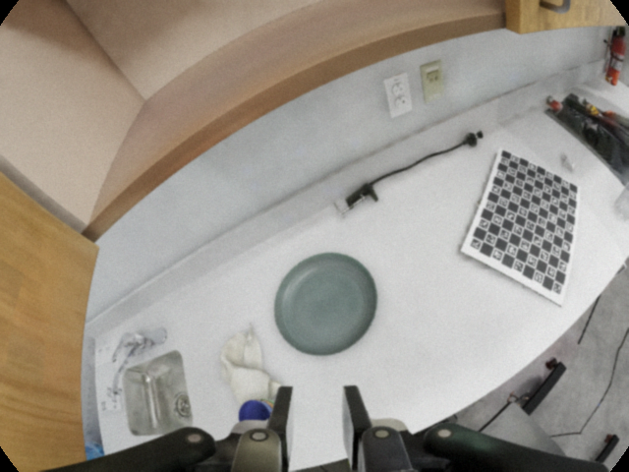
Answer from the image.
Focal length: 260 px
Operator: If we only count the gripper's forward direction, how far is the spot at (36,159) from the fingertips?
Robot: 0.005 m
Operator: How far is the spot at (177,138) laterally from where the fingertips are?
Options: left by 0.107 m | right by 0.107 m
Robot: left by 0.107 m
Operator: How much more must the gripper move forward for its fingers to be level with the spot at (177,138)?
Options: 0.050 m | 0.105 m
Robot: 0.050 m
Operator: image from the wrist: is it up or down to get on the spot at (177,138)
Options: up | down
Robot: up
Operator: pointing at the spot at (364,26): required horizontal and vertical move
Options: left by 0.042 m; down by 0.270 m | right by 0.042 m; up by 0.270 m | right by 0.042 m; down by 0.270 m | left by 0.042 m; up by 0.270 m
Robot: right by 0.042 m; up by 0.270 m
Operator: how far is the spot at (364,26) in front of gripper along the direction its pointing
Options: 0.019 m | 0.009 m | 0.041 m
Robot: 0.041 m
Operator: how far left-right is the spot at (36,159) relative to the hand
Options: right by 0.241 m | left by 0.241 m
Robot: left by 0.241 m
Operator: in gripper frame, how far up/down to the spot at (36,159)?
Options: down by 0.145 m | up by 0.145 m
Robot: up by 0.145 m
